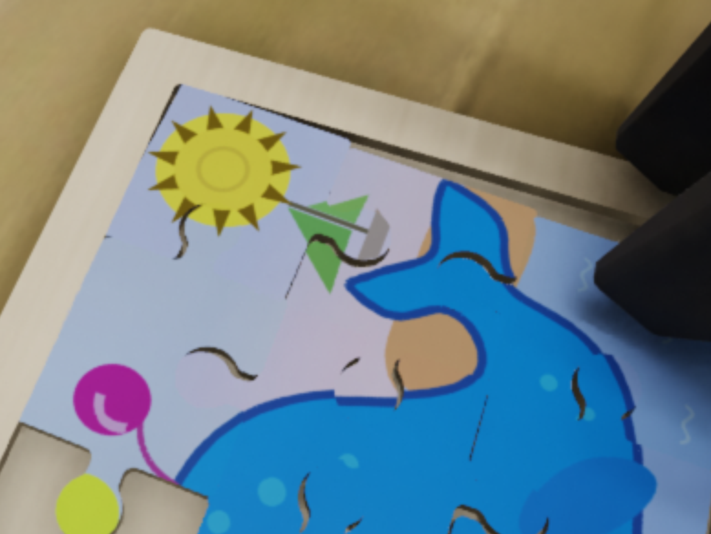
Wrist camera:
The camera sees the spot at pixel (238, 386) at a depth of 5.0in.
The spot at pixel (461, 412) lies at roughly 5.1in from the camera.
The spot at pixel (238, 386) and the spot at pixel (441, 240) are 1.5in apart.
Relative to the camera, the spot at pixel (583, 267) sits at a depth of 5.6in.
